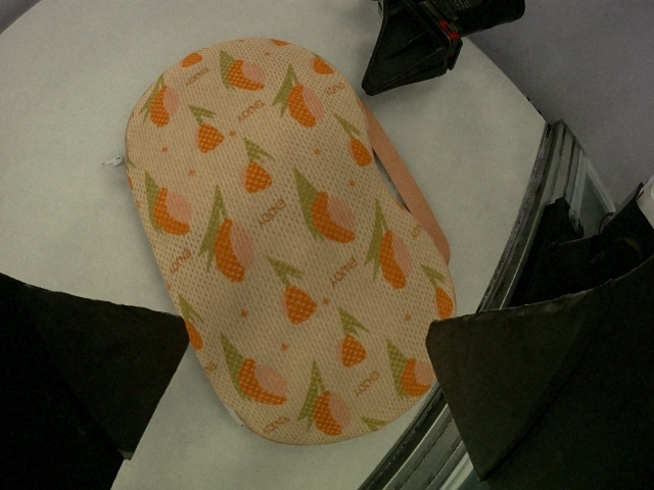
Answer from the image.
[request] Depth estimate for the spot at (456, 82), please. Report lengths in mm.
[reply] around 323 mm
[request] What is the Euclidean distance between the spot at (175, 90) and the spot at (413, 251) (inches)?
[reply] around 8.0 in
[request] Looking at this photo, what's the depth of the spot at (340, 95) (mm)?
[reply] around 203 mm
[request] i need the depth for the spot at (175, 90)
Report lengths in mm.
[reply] around 180 mm
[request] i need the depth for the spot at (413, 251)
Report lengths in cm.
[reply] around 19.6 cm
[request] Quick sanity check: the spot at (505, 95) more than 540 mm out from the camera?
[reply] nope
